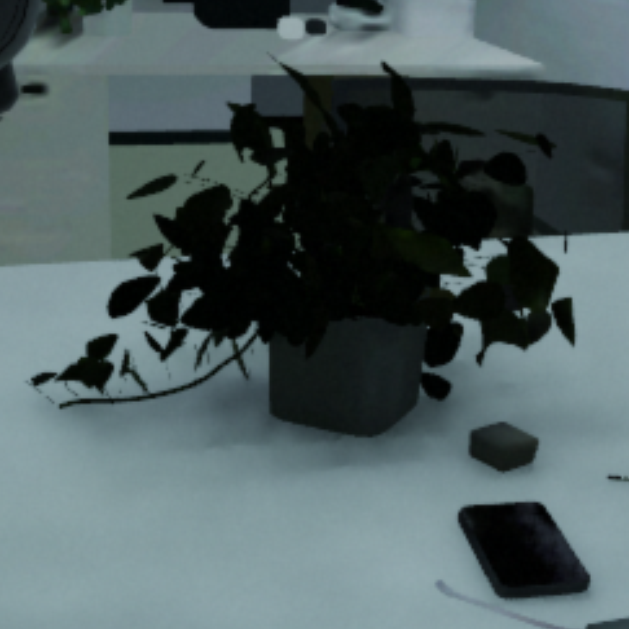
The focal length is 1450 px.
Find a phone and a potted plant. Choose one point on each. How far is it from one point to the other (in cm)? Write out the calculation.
Phone: pixel (521, 562), depth ≈ 116.5 cm
Potted plant: pixel (379, 322), depth ≈ 138.3 cm
Gap in the image plane ≈ 22.0 cm
Depth gap = 138.3 − 116.5 = 21.8 cm
Straight-line distance = √(gap in the image plane² + depth gap²) = √(22.0² + 21.8²) = 31.0 cm
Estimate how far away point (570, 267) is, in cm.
204.1
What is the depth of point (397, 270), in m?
1.32
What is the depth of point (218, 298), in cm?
134.7
